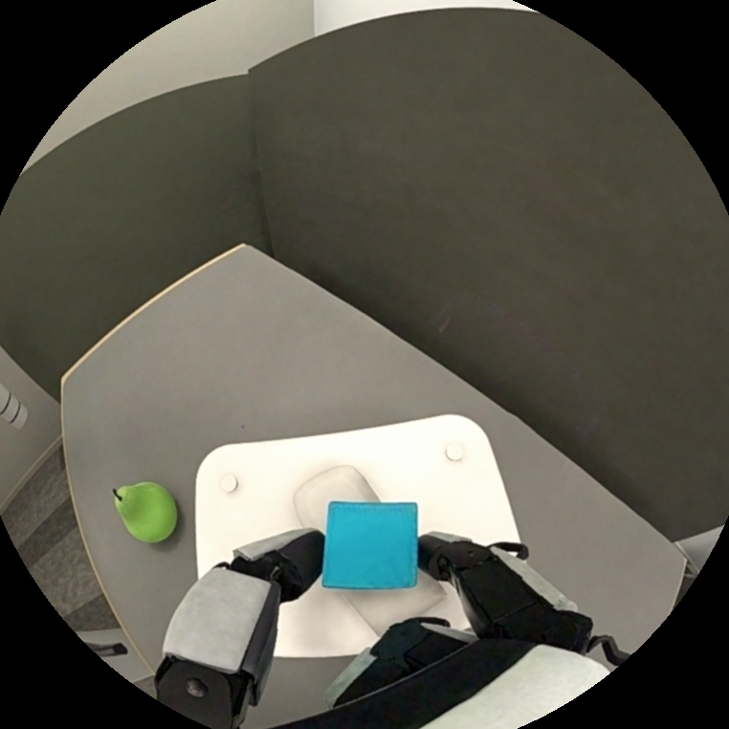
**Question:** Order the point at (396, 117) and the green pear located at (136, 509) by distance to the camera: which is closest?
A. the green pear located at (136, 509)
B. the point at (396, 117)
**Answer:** A. the green pear located at (136, 509)

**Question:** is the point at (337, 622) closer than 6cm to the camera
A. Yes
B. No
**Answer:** B. No

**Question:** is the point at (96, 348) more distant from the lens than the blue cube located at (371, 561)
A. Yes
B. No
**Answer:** A. Yes

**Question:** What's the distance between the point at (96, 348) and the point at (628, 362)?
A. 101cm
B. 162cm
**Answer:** A. 101cm

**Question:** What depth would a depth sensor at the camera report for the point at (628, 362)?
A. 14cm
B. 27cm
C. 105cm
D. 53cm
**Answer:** B. 27cm

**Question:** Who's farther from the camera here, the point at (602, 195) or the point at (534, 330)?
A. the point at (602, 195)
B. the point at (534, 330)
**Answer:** B. the point at (534, 330)

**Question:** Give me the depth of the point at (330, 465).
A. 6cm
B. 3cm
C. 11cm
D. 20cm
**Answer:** D. 20cm

